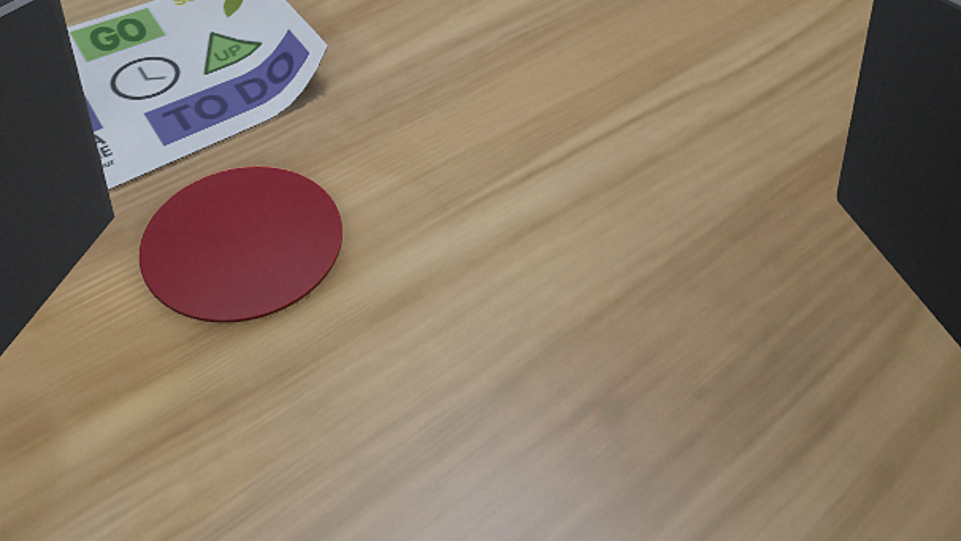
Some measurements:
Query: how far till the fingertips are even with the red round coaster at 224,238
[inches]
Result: 9.0 inches forward.
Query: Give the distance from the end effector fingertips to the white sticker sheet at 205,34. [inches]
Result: Around 16.3 inches, I'd say.
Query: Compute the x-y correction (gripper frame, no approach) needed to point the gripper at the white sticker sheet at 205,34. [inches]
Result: Move 6.2 inches left and 3.9 inches down.
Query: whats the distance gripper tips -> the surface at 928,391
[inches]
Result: That's about 12.2 inches.
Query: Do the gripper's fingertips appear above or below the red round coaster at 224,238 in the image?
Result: The gripper's fingertips appear above the red round coaster at 224,238 in the image.
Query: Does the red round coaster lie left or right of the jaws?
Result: From what I can see, left.
